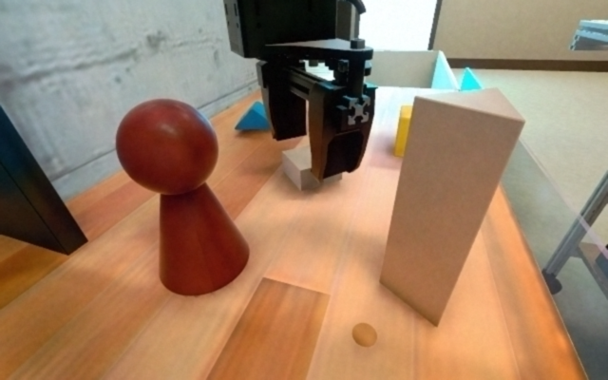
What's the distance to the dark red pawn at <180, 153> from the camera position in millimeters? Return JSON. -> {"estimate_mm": 83}
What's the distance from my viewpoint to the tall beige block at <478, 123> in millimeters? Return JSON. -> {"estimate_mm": 62}
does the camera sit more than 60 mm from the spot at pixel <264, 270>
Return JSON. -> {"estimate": true}
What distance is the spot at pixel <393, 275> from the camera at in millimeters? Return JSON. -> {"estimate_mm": 103}
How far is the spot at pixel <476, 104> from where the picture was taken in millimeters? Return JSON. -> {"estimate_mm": 64}
